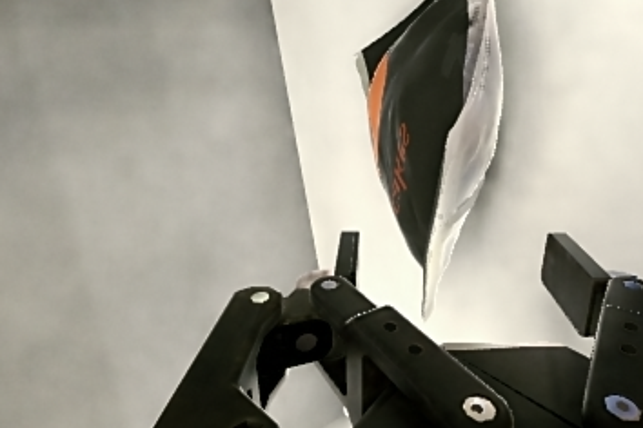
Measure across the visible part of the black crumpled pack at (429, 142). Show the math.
Physical size ≈ 6.9 cm
Edges: (372, 153), (497, 131)
Size in pixels = sqrt((497 - 372)^2 + (153 - 131)^2) = 127 px
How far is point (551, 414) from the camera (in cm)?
8.3
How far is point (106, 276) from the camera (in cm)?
34.0
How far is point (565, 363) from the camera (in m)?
0.096
